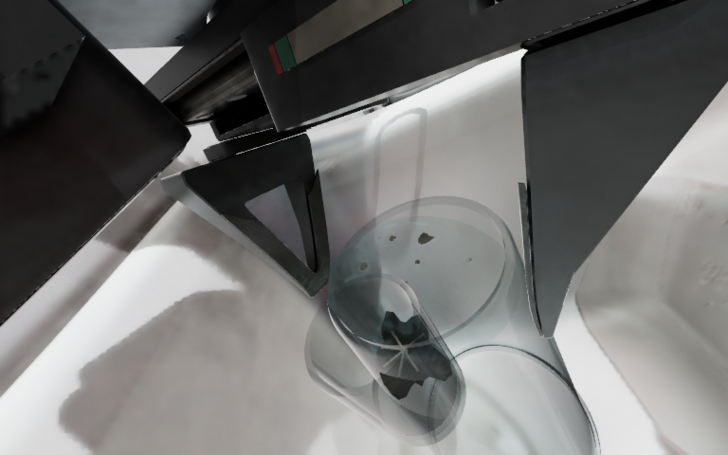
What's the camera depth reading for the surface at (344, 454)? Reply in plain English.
In camera coordinates, the surface at (344, 454) has a depth of 0.165 m.

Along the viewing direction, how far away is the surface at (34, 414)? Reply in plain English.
Along the camera's viewing axis, the surface at (34, 414) is 0.073 m out.

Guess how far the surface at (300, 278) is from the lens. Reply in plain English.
Measured from the camera, the surface at (300, 278) is 0.133 m away.

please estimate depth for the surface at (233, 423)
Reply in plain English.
Relative to the camera, the surface at (233, 423) sits at a depth of 0.109 m.

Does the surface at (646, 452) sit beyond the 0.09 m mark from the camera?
yes

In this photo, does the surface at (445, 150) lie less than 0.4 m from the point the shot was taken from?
yes

